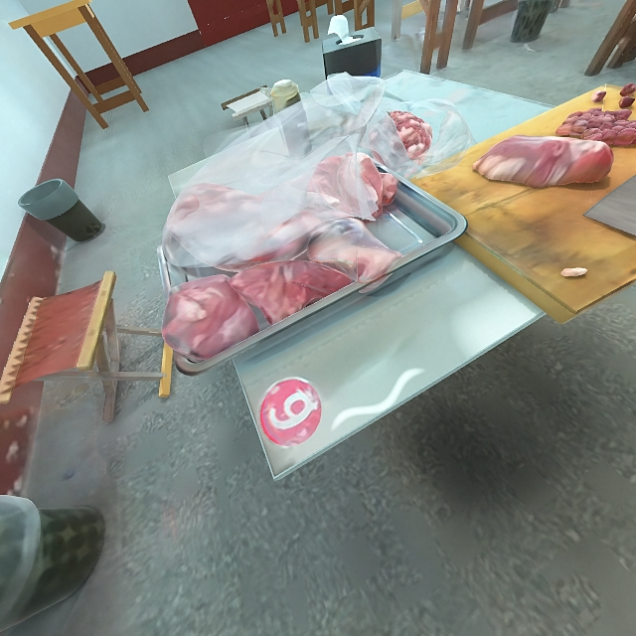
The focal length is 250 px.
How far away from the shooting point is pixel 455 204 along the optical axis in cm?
37.7

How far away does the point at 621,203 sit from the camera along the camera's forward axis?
0.32 meters

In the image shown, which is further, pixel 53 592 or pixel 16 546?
pixel 53 592

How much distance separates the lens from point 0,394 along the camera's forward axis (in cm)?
56.9

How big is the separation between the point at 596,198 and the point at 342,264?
35.5cm

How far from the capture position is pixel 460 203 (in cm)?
37.6

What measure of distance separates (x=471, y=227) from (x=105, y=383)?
1048mm

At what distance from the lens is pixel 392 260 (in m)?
0.32

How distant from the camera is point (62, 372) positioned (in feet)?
2.19

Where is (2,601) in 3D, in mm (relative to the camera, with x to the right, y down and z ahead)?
(-571, 513, 445)

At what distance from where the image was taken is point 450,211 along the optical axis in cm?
35.6

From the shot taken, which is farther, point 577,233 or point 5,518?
point 5,518

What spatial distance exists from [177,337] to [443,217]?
1.319 feet

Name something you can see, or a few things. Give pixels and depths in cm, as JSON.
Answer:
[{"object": "clear plastic bag", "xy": [255, 192], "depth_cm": 36.5}, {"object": "red stool", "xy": [75, 340], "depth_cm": 65.0}]

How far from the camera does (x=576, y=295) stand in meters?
0.27

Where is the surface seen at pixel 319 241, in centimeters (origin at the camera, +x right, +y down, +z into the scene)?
(0.2, -11.1, 35.8)

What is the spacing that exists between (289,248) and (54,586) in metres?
0.88

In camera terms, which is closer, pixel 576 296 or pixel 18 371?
pixel 576 296
